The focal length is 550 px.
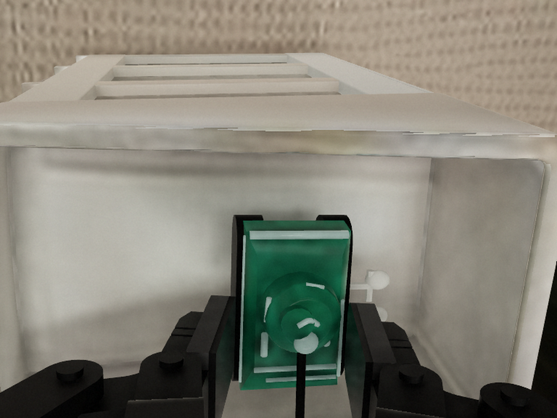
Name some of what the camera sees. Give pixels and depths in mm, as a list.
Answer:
- green toy tank (272,281): 147 mm

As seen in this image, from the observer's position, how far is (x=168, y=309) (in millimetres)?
189

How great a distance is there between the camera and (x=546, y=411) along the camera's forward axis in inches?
3.90

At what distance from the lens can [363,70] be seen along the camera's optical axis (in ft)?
0.861

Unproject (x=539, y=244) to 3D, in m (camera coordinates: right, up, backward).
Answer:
(0.064, -0.009, -0.135)

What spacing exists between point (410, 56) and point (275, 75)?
0.395 feet

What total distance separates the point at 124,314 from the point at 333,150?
0.325 feet

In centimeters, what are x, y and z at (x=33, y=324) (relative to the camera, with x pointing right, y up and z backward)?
(-8.1, -3.8, -18.3)

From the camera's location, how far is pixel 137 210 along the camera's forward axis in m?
0.175

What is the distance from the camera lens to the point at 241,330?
15.3cm

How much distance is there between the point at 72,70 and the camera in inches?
10.09

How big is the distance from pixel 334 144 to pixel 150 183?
0.225 feet

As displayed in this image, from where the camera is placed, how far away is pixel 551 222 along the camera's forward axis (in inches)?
5.23

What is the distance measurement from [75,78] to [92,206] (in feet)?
0.272

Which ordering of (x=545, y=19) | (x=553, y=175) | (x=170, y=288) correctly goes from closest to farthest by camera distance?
(x=553, y=175), (x=170, y=288), (x=545, y=19)

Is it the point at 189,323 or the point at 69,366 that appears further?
the point at 189,323

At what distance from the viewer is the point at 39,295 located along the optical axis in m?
0.180

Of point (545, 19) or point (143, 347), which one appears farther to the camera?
point (545, 19)
